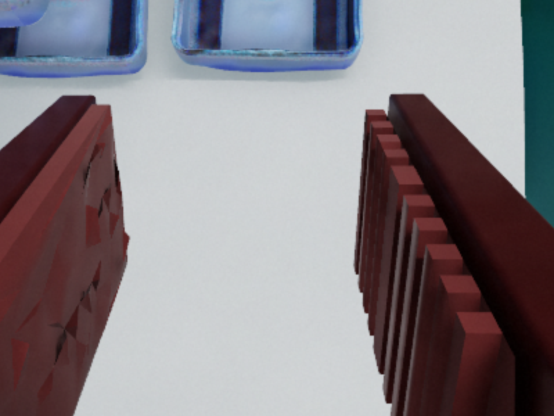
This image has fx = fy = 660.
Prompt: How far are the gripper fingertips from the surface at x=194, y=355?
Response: 144 mm

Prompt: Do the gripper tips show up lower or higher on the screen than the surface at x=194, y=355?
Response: higher

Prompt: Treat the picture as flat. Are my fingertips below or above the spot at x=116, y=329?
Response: above

